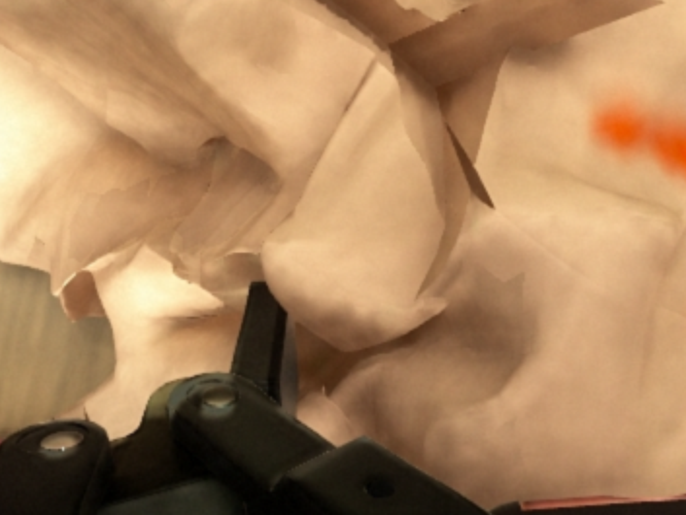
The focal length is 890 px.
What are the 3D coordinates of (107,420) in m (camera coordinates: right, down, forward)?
(-0.048, 0.033, 0.181)

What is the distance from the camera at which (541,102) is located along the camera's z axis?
5.48 inches

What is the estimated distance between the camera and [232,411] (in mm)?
109

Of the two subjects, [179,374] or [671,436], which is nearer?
[671,436]

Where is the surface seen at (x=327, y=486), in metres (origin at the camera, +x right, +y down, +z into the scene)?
(-0.002, 0.023, 0.090)

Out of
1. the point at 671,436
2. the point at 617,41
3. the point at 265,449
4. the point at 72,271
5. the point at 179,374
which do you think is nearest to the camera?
the point at 265,449

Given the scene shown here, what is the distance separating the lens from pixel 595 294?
0.360 ft

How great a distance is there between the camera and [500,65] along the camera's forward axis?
0.486ft

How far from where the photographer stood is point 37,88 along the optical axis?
0.22m

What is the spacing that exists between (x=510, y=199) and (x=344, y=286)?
0.094ft

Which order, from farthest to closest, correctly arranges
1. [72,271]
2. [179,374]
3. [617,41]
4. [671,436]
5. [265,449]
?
1. [72,271]
2. [179,374]
3. [617,41]
4. [671,436]
5. [265,449]

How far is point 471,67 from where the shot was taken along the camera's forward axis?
0.546ft

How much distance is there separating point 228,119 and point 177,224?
2.3 centimetres

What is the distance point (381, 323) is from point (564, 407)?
2.9 centimetres

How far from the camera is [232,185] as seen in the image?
18.3cm

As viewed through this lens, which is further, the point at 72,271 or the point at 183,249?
the point at 72,271

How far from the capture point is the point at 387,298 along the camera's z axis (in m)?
0.13

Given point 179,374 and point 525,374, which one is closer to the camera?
point 525,374

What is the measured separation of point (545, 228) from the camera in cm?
11.0

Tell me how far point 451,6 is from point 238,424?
9.3 centimetres

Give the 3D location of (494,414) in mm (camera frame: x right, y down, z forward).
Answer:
(18, 19, 108)

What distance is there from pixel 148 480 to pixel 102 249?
0.09 meters

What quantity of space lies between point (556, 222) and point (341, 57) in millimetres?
65
